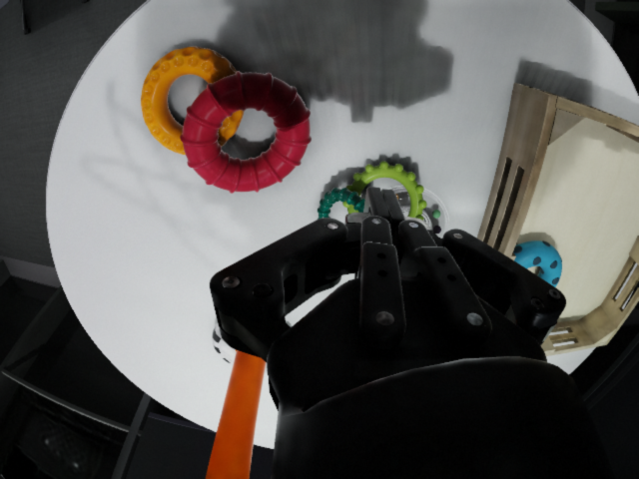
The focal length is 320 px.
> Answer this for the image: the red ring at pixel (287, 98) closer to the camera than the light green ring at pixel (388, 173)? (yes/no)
yes
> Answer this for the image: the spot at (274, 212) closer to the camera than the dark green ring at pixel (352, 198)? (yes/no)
no
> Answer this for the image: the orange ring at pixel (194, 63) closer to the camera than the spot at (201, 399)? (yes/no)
yes
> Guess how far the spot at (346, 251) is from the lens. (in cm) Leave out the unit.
12.3
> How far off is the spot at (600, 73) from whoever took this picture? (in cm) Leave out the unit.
18.3
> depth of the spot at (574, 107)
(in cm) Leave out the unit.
16.2
